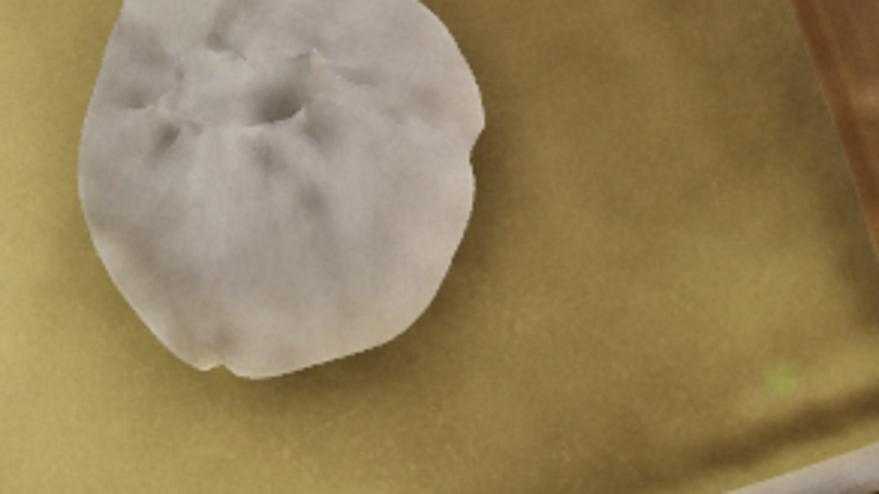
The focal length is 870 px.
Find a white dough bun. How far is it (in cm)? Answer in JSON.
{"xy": [302, 155], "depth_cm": 6.8}
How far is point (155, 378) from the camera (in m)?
0.086
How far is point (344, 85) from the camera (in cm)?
7.1
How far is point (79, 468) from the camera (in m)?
0.082
